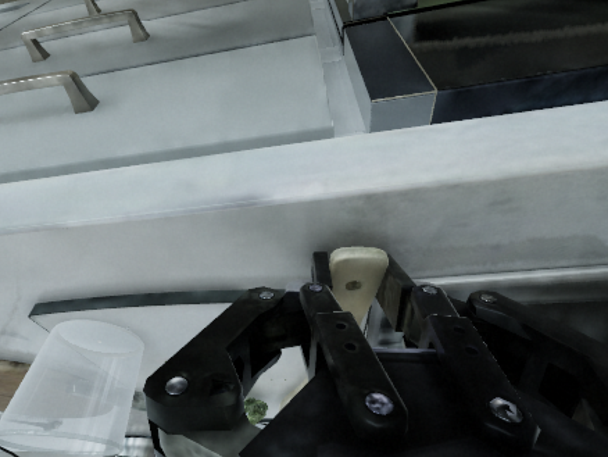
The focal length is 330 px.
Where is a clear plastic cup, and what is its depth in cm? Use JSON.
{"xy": [92, 382], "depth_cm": 18.3}
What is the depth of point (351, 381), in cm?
7.5
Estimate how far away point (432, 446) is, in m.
0.07
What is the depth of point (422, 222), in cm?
14.8
